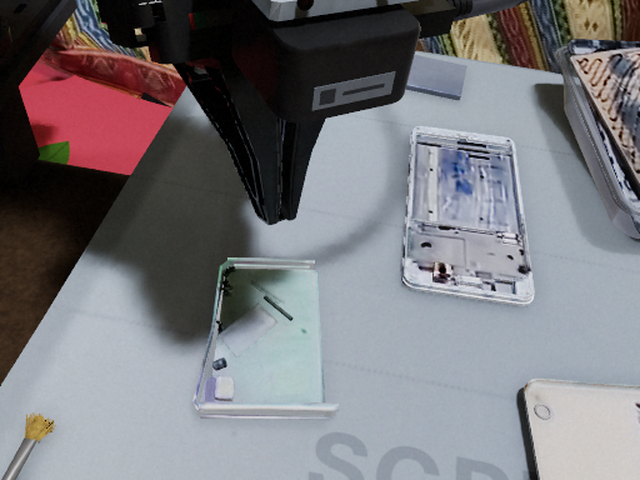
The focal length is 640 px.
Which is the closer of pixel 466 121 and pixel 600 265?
pixel 600 265

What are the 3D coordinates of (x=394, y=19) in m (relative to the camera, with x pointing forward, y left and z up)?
(0.172, -0.020, 0.059)

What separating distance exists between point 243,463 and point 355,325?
3.36 inches

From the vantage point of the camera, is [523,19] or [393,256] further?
[523,19]

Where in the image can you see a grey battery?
(429, 74)

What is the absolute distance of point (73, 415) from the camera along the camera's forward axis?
0.27 metres

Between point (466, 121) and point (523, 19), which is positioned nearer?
point (466, 121)

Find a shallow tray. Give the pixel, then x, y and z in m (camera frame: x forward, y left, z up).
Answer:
(278,364), at (0.289, 0.019, -0.056)

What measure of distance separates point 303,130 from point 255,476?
139 millimetres

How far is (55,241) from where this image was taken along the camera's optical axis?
18.26 inches

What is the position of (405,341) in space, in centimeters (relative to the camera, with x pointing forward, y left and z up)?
(30.5, -4.1, -4.9)

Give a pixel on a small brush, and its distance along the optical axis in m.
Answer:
(15, 466), 0.246 m

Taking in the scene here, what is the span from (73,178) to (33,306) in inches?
5.04

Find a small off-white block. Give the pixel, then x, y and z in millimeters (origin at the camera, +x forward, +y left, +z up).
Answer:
[223,391], at (275, 42, -65)

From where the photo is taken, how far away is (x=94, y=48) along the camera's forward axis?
72.2cm

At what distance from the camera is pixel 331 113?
0.573 feet

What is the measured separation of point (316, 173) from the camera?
0.38 meters

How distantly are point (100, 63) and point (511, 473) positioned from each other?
0.65 meters

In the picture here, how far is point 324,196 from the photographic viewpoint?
1.216ft

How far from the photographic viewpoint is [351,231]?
1.158 ft

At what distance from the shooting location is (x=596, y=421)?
10.97 inches
